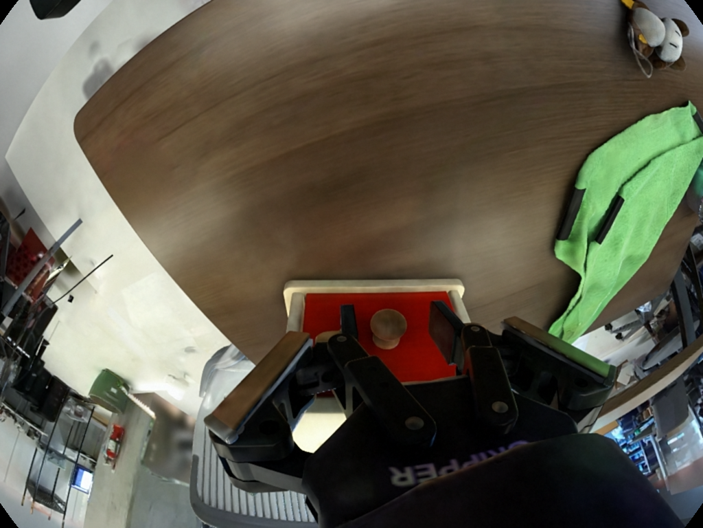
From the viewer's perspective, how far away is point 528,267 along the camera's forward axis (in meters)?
0.23

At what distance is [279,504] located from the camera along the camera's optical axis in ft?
1.41

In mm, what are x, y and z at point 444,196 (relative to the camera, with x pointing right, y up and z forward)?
(62, 45, 186)

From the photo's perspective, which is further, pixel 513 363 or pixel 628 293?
pixel 628 293

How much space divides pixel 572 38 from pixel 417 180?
5.99 inches

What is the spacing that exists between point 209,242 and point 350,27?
0.564ft

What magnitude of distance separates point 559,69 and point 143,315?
1.78 meters

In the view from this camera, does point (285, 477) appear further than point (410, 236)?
No

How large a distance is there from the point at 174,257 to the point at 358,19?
0.697 ft

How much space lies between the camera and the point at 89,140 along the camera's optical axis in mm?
137

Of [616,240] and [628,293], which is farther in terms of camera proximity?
[628,293]

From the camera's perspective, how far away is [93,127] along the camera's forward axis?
5.20 inches

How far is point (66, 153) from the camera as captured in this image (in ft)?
2.37

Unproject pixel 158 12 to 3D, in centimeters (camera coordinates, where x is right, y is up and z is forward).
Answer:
(-57.6, 75.2, 50.4)

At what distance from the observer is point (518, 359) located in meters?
0.11

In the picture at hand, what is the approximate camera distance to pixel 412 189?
18.2 cm

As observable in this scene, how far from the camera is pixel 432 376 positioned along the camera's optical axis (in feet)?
0.55
